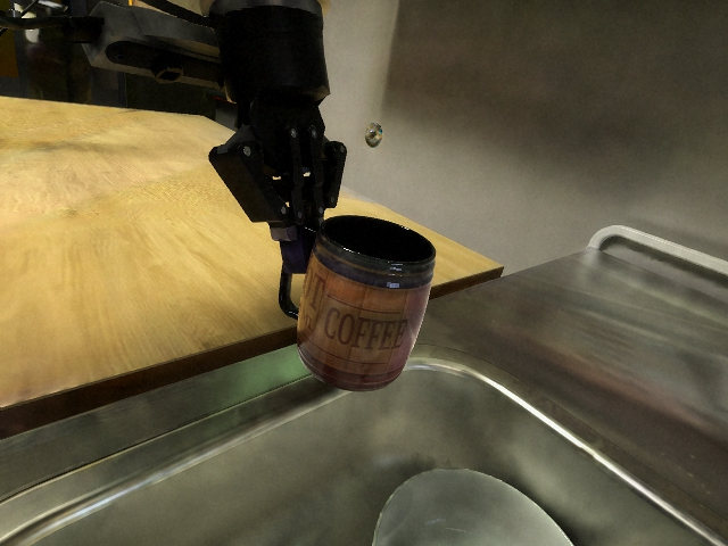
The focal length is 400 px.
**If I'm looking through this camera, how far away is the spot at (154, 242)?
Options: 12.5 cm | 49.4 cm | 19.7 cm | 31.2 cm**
49.4 cm

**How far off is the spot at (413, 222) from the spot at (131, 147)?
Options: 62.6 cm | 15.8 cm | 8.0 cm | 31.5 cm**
62.6 cm

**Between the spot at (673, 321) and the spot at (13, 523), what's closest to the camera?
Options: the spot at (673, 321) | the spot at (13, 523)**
the spot at (13, 523)

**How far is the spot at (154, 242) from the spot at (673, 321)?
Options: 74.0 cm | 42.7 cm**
74.0 cm

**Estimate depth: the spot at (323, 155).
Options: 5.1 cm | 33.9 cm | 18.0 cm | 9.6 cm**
33.9 cm

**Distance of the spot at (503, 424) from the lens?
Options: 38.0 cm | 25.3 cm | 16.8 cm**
38.0 cm

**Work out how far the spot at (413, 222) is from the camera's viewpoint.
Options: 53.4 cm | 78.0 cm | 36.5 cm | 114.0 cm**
78.0 cm

